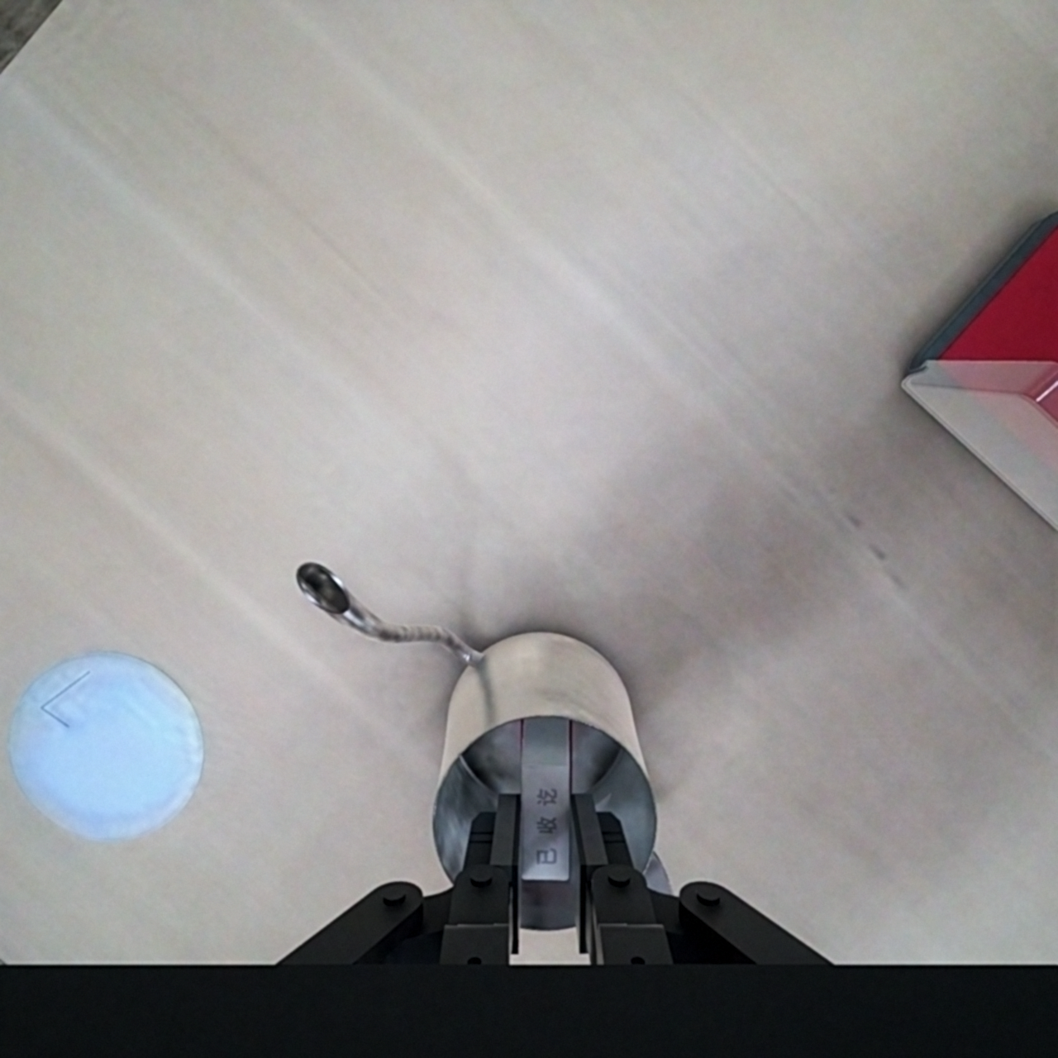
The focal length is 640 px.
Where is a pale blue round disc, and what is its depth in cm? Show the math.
Location: (100, 768)
Opposite edges: (7, 746), (204, 746)
Apparent span = 204 - 7 = 197 px
True span ≈ 7.9 cm
Depth = focal length × true span / apparent span = 640 × 7.9 / 197 = 25.7 cm
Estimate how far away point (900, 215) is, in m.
0.24
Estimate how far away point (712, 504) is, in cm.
25.2
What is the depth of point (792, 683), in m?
0.26
